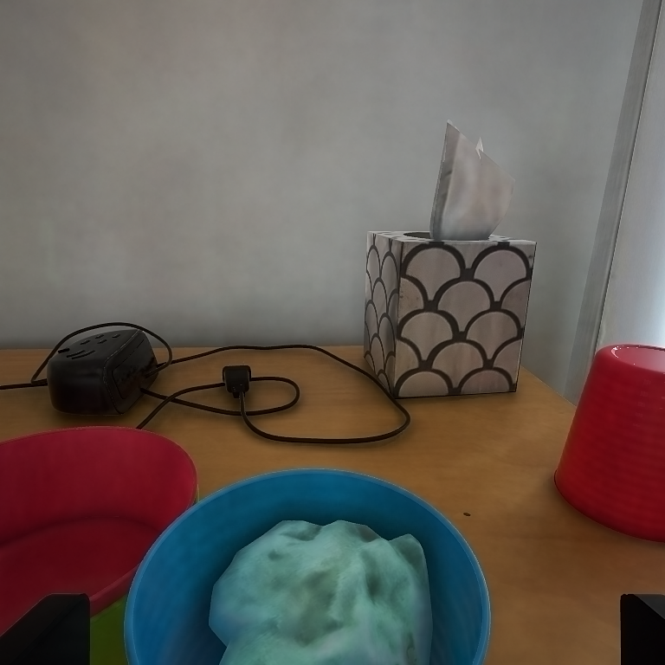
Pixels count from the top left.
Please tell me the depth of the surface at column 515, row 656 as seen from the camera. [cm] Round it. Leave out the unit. 17
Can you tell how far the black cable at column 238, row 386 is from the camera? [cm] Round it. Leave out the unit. 37
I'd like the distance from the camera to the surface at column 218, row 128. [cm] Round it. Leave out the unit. 48
